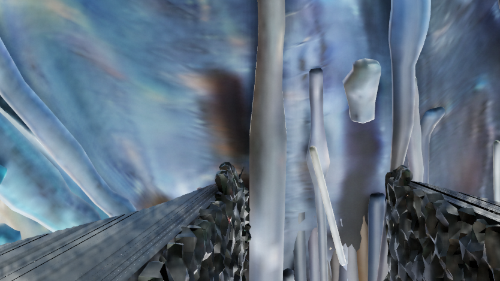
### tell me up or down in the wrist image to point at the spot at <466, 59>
Up.

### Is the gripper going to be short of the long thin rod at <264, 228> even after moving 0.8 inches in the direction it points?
No.

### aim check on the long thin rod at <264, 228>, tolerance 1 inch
Yes.

